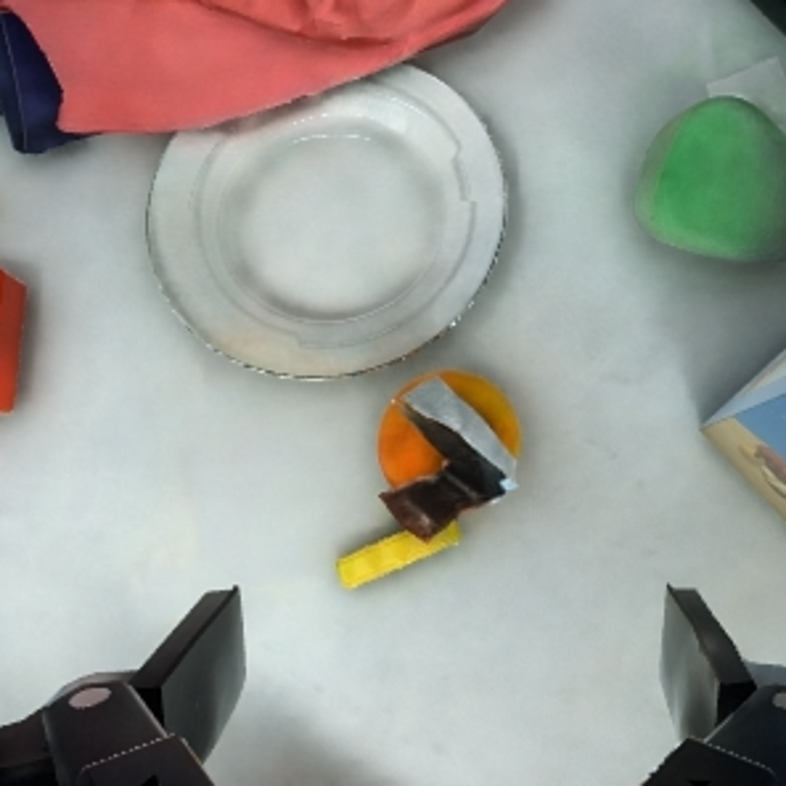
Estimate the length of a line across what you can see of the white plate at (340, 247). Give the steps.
Physical size ~ 15.4 cm
Edge pixels: (158, 287), (505, 180)
Size in the image = sqrt((505 - 158)**2 + (287 - 180)**2) = 363 px
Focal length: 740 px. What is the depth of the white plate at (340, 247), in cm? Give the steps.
Distance from the camera = focal length * physical size / size in the image = 740 * 15.4 / 363 = 31.4 cm
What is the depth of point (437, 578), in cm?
31.6
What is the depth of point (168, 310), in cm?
33.5
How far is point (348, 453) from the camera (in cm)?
32.5
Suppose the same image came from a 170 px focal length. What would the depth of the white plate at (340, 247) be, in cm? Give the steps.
Distance from the camera = focal length * physical size / size in the image = 170 * 15.4 / 363 = 7.2 cm
